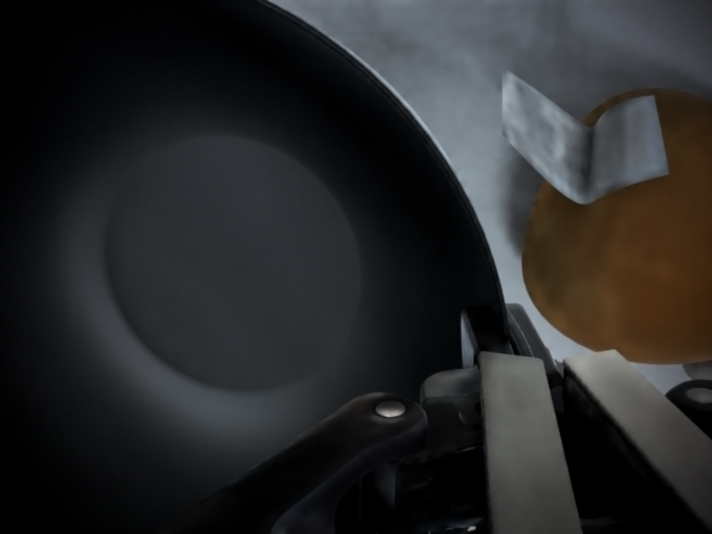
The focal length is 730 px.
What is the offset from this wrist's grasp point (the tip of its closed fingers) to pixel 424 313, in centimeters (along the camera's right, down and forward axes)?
(-1.2, -0.5, 3.9)

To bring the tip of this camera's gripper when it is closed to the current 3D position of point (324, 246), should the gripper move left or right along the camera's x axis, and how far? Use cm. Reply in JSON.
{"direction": "left", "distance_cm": 4.1}

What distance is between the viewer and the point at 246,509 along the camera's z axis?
0.099m

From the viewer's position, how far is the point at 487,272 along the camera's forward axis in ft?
0.524

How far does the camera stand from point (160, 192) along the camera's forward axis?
8.91 inches

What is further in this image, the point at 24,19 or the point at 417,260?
the point at 417,260

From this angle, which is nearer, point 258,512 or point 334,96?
point 258,512

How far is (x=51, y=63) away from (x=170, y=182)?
48mm

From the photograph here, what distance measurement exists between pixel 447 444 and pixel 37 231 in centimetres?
16.3

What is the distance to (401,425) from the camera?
0.116 m

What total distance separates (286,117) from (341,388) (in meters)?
0.086

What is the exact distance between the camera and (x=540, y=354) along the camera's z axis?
0.140 m

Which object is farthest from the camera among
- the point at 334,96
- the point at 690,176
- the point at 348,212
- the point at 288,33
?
the point at 690,176

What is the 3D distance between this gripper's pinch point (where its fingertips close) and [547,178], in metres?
0.089

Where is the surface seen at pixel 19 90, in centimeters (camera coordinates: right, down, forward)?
(-9.0, -4.7, 19.7)

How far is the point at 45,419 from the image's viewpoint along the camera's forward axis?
23.4 centimetres

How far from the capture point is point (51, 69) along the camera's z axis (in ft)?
0.640

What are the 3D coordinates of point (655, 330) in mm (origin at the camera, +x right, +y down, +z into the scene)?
(107, 23, 263)

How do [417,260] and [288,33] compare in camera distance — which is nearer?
[288,33]

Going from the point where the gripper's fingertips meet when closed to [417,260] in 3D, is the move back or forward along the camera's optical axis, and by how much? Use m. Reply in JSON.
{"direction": "forward", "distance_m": 0.036}

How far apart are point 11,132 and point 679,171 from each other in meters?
0.204

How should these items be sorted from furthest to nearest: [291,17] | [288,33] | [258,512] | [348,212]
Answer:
[348,212] → [288,33] → [291,17] → [258,512]

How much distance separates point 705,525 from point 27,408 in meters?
0.208

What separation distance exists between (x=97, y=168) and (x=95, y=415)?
0.081 m

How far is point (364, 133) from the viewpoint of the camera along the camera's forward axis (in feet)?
0.639

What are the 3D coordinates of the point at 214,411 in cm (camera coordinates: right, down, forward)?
(-4.7, 4.8, 24.6)

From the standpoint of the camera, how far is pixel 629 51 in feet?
1.017
